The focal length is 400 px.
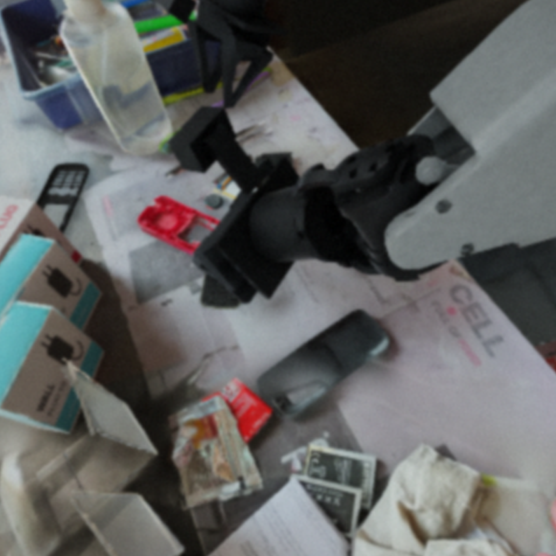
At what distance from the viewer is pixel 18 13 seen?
1.991 ft

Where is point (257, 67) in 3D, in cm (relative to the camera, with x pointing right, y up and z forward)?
(-2.4, 25.0, 49.7)

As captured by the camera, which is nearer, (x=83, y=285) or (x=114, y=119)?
(x=83, y=285)

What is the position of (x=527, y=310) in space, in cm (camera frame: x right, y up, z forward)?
(59.1, -8.0, 95.2)

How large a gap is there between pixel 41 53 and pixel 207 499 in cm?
67.2

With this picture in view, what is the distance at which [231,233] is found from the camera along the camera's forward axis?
0.311 m

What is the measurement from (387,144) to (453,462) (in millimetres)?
235

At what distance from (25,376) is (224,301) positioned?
17.3 cm

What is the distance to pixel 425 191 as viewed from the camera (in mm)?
211

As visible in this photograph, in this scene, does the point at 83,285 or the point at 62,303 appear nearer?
the point at 62,303

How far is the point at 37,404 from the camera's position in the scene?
0.295 m

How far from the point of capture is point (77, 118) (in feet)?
1.752

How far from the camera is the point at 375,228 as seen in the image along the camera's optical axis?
8.87 inches

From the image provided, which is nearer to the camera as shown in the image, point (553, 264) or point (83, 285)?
point (83, 285)

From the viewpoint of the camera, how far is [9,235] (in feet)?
1.117

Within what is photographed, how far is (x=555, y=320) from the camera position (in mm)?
934

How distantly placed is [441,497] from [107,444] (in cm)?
26.2
